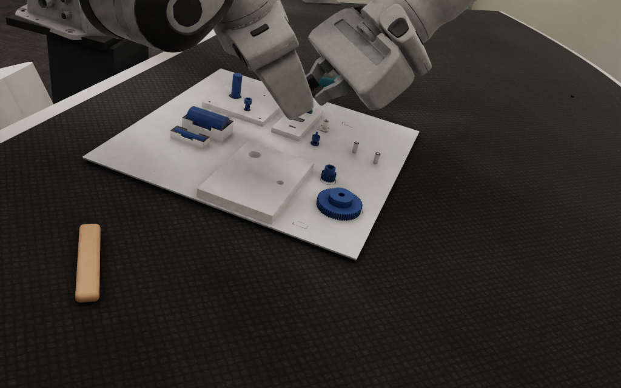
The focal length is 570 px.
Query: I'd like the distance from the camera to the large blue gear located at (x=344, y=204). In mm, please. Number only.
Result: 731
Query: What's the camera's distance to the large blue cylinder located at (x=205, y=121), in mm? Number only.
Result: 835
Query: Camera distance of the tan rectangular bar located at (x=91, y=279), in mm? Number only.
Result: 569
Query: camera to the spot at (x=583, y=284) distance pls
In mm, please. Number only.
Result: 717
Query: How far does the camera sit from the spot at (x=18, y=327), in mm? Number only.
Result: 522
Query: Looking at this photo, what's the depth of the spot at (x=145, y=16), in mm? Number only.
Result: 567
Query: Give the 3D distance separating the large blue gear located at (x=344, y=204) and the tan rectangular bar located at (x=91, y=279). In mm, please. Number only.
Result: 317
